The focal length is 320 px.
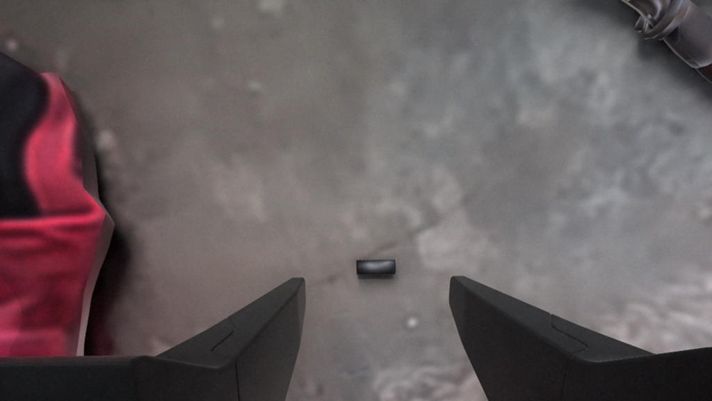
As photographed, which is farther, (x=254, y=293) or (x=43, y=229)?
(x=254, y=293)

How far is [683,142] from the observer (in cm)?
12.4

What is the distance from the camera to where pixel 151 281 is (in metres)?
0.130

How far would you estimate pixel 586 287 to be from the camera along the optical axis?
133 millimetres

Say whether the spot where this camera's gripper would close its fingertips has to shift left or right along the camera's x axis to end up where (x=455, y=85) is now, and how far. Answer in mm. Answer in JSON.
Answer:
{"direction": "right", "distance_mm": 30}

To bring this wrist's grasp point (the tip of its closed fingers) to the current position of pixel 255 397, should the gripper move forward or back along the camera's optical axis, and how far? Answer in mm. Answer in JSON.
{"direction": "back", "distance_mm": 44}

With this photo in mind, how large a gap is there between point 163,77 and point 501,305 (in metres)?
0.134

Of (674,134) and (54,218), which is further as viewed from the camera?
(674,134)

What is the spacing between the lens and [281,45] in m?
0.117

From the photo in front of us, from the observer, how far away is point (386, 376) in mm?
140

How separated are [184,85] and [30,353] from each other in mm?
100

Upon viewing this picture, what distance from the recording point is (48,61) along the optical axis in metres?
0.115

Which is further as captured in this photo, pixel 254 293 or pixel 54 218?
pixel 254 293

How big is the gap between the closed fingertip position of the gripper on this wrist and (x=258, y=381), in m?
0.051

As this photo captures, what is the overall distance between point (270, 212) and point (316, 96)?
0.158 feet

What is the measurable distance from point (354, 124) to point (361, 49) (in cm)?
2.7

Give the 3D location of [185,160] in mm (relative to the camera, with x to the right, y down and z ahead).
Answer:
(-65, -15, 122)

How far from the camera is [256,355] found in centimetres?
6.4

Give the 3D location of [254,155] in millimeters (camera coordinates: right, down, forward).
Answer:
(-39, -17, 123)

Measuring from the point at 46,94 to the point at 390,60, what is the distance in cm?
11.9

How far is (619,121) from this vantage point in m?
0.124

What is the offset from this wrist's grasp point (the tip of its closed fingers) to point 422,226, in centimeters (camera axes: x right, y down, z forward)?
(2.0, -2.0, 2.2)

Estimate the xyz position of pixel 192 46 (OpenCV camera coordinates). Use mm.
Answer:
(-59, -56, 116)

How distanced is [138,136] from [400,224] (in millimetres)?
106

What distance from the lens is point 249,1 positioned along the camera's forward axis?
114mm
